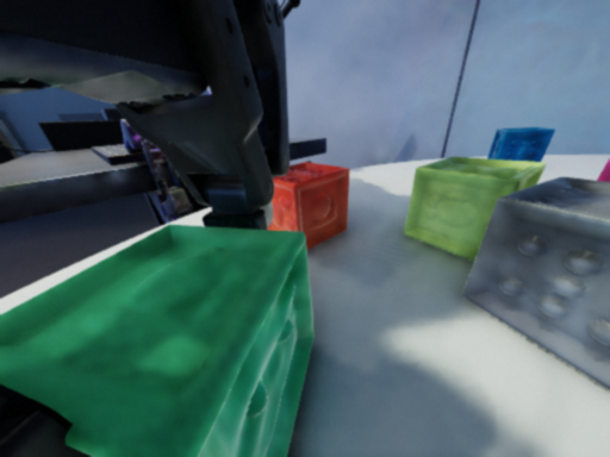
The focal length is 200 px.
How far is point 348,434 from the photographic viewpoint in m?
0.062

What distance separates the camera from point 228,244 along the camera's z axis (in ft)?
0.218

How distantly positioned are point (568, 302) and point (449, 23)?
115.3 cm

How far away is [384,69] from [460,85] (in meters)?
0.345

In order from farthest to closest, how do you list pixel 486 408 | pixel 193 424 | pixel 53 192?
pixel 53 192 → pixel 486 408 → pixel 193 424

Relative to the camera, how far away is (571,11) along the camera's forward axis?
1.931 ft

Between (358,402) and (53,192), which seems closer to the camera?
(358,402)

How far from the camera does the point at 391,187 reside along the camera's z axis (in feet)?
0.912

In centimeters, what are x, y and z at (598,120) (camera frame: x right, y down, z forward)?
(90.9, -33.4, 62.4)

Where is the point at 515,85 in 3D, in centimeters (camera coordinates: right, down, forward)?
(74.1, -50.6, 71.0)

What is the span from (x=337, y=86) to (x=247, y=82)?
136.8 cm

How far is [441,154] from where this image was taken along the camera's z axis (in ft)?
3.060

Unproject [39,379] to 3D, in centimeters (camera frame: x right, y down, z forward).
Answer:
(-4.0, 2.3, 3.0)

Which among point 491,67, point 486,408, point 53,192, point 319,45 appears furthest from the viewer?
point 319,45

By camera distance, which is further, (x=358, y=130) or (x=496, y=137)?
(x=358, y=130)

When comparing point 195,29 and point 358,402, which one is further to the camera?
point 358,402

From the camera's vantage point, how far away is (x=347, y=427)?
0.064m

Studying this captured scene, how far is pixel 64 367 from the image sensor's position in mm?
34

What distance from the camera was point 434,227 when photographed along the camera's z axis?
5.74 inches

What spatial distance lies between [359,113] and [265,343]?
4.282 ft

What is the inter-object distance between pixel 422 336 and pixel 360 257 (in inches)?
2.40

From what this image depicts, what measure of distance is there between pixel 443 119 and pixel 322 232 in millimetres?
1048

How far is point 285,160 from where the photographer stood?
0.080m
